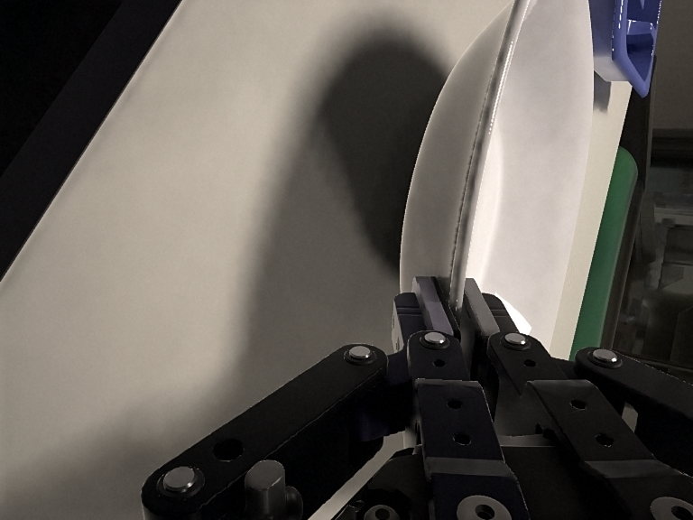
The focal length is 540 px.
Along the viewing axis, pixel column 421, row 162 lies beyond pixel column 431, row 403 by 9 centimeters.
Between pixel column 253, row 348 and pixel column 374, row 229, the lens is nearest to pixel column 253, row 348.
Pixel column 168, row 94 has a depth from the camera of 13 centimeters.
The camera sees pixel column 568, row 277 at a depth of 67 centimeters.
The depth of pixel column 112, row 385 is 13 centimeters.
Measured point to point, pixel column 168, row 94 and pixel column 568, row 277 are 63 centimeters apart.
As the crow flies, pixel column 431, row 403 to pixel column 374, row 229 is 14 centimeters.
